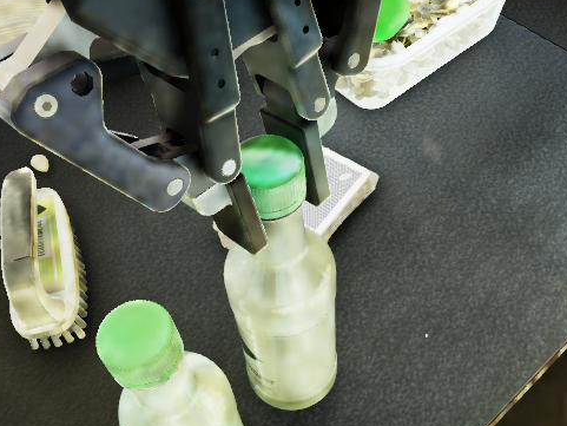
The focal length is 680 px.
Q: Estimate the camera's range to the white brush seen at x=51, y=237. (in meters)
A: 0.42
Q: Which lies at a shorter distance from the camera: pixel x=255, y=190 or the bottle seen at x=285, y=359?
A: pixel x=255, y=190
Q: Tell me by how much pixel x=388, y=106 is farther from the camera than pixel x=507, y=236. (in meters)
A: 0.07
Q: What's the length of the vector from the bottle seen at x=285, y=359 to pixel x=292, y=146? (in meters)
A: 0.11
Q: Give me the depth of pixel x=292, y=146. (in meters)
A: 0.23
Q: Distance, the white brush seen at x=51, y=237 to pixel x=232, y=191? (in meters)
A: 0.24
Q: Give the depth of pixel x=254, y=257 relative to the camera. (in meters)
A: 0.26
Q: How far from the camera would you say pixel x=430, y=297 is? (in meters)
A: 0.41
